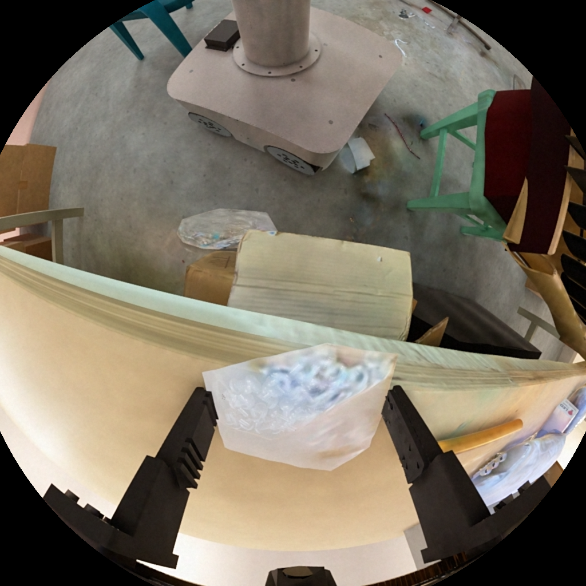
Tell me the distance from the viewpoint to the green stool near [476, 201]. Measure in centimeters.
~38.0cm
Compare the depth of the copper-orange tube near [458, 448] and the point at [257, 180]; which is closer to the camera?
The copper-orange tube near [458, 448]
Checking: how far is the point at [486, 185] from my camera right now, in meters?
~0.340m
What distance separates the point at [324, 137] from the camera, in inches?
~18.4in
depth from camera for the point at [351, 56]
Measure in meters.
~0.366m
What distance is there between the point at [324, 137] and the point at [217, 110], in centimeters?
~30.1cm
